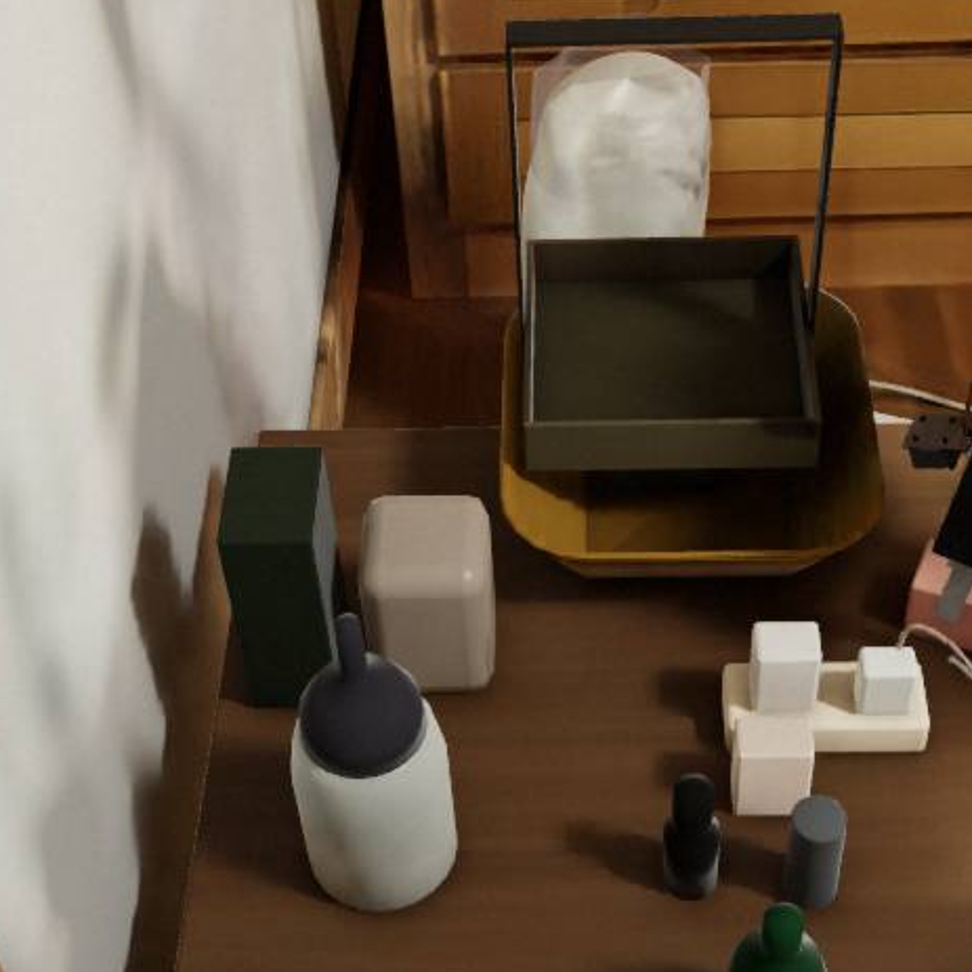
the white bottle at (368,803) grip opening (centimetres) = 8
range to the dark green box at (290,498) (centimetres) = 102
